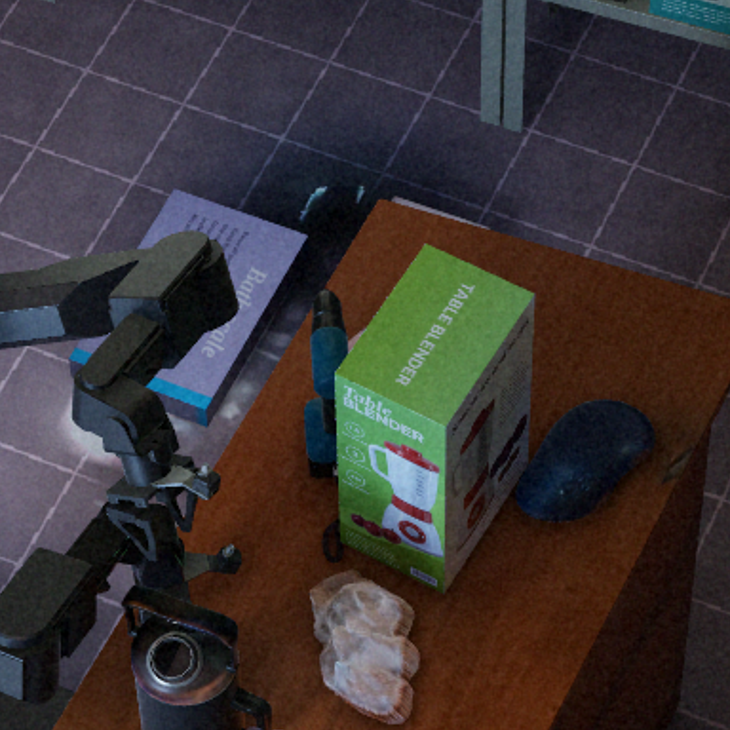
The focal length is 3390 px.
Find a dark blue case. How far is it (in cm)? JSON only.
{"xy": [616, 436], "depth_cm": 462.2}
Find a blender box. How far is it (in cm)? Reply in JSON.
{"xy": [441, 400], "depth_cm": 423.1}
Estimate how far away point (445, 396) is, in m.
4.235
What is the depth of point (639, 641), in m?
4.983
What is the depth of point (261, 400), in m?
4.721
